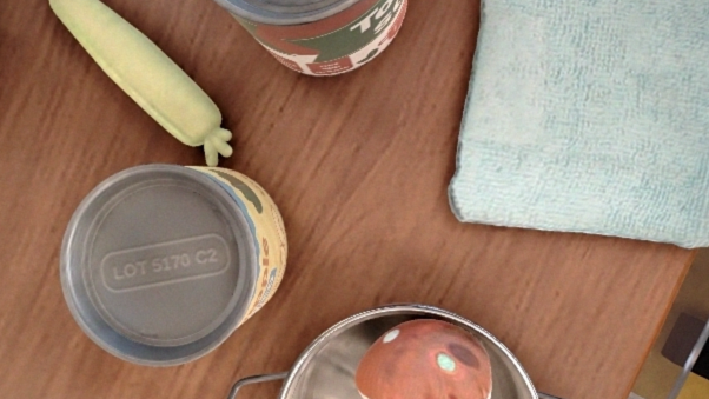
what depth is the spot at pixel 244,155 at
25.7 centimetres.
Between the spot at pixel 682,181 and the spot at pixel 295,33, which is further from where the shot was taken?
The spot at pixel 682,181.
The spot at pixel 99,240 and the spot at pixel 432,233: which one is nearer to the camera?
The spot at pixel 99,240.
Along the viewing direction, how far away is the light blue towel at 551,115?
23.9 centimetres.
